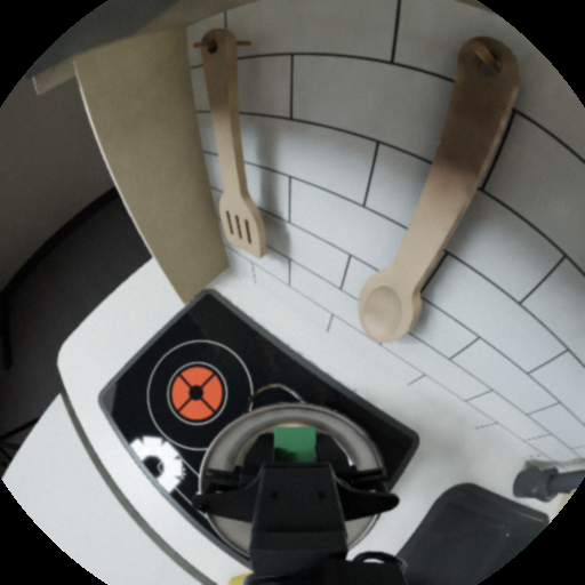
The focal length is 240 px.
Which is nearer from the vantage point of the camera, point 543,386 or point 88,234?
point 543,386

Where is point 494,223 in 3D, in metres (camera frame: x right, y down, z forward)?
(0.085, -0.029, 0.072)

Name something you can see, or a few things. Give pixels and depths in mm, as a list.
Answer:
- wooden spoon (390, 304): 115 mm
- wooden slotted spatula (241, 216): 149 mm

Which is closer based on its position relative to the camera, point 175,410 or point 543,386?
point 543,386

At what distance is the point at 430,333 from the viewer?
0.459 ft

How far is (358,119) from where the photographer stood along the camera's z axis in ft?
0.272

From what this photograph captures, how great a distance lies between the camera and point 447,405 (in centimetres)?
17.7

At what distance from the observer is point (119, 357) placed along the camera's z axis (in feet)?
0.697

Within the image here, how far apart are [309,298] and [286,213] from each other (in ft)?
0.280

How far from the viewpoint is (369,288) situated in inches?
4.62

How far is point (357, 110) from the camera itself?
0.262 ft

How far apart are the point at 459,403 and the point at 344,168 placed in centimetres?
21.3

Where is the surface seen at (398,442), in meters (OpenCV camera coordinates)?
(0.093, 0.132, 0.167)

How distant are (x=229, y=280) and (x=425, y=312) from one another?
212mm

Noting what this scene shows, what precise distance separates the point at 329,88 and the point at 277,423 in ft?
0.741

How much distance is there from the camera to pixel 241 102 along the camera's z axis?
0.110 m

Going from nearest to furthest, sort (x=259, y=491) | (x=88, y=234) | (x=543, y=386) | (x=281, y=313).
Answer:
(x=259, y=491) < (x=543, y=386) < (x=281, y=313) < (x=88, y=234)

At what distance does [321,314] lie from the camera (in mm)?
220
